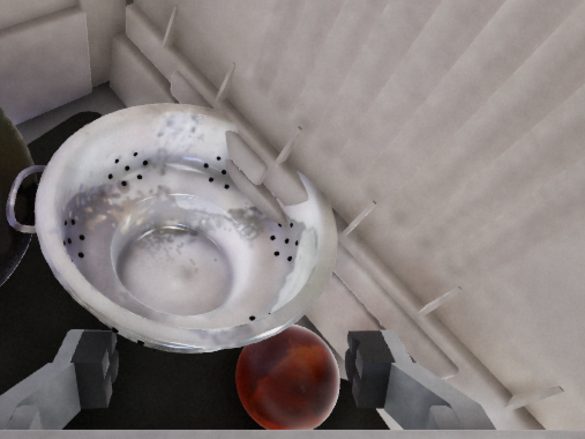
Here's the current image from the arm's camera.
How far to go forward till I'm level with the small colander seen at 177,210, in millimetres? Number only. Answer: 59
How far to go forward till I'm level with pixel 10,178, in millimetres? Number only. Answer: 27
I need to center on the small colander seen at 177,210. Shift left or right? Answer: left
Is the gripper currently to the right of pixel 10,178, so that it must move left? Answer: Yep
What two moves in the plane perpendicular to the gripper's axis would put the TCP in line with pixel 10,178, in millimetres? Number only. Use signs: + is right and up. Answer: (-78, 50)
